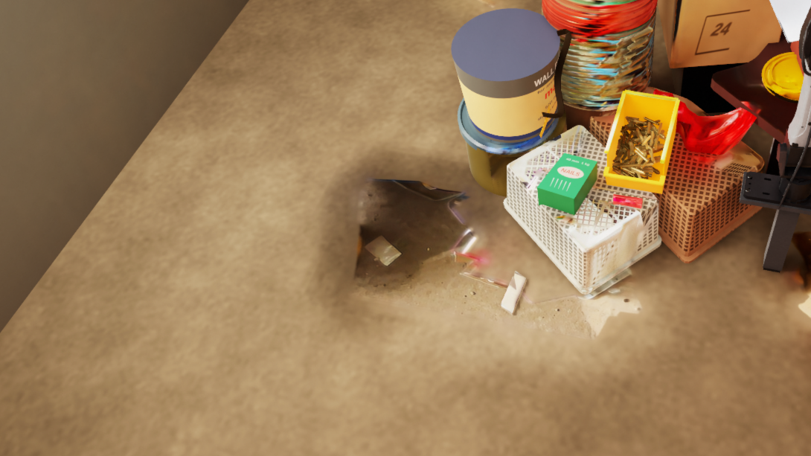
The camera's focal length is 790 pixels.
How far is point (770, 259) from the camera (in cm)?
186.2
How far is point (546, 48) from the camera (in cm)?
187.5
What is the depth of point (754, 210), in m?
2.003
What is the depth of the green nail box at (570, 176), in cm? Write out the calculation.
True span ≈ 14.0 cm
Edge pixels: (552, 207), (583, 157)
Span in pixels = √((583 - 552)² + (207 - 157)²) = 59 px
Distance = focal length × true span / span in pixels = 790 × 14.0 / 59 = 187.5 cm
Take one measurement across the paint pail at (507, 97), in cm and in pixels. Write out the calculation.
True span ≈ 49.7 cm
Edge pixels: (503, 196), (512, 8)
Span in pixels = √((512 - 503)² + (196 - 8)²) = 188 px
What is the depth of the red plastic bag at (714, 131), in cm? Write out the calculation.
True span ≈ 9.6 cm
Edge pixels: (712, 153), (716, 115)
Span in pixels = √((716 - 712)² + (153 - 115)²) = 38 px
Distance = focal length × true span / span in pixels = 790 × 9.6 / 38 = 199.6 cm
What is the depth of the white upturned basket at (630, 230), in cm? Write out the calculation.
True span ≈ 37.4 cm
Edge pixels: (533, 149), (634, 263)
Span in pixels = √((634 - 533)² + (263 - 149)²) = 152 px
Distance = focal length × true span / span in pixels = 790 × 37.4 / 152 = 194.4 cm
